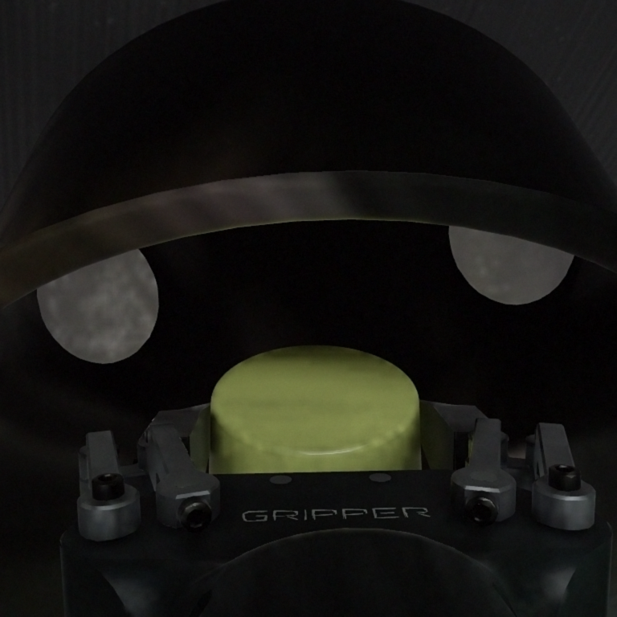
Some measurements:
Query: i need the depth for the point at column 298, row 335
(a) 289 millimeters
(b) 589 millimeters
(c) 142 millimeters
(d) 1199 millimeters
Result: a
Query: i need the depth for the point at column 447, row 446
(a) 173 millimeters
(b) 91 millimeters
Result: a
Query: i need the depth for the point at column 539, row 145
(a) 138 millimeters
(b) 72 millimeters
Result: a
Query: i need the depth for the point at column 232, row 536
(a) 55 millimeters
(b) 109 millimeters
Result: b
Query: i need the depth for the point at column 476, row 521
(a) 160 millimeters
(b) 109 millimeters
Result: b
Query: i need the depth for the point at column 348, row 125
(a) 123 millimeters
(b) 59 millimeters
Result: a
Query: How much distance separates the camera from the point at column 365, row 602?
(a) 68 millimeters
(b) 324 millimeters
(c) 149 millimeters
Result: a
